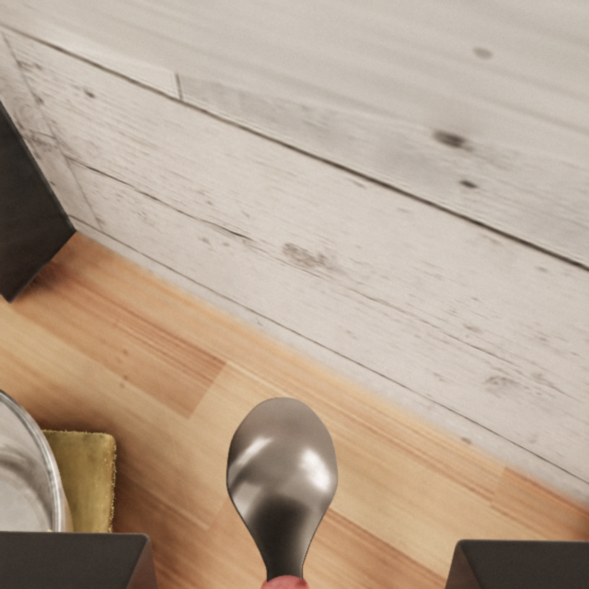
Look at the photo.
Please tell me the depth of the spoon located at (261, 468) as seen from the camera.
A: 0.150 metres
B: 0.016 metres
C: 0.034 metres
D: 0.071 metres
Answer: A: 0.150 metres
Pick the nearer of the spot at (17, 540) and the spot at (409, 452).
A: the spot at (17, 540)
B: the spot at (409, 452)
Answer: A: the spot at (17, 540)
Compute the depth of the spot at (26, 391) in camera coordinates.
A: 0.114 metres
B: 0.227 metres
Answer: B: 0.227 metres
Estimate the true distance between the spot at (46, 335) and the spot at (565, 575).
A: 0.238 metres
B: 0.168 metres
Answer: A: 0.238 metres
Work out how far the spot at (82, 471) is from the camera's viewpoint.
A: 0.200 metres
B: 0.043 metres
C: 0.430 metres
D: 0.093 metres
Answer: A: 0.200 metres
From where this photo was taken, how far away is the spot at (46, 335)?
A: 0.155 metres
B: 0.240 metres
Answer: B: 0.240 metres
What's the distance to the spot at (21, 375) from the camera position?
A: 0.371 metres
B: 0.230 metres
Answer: B: 0.230 metres
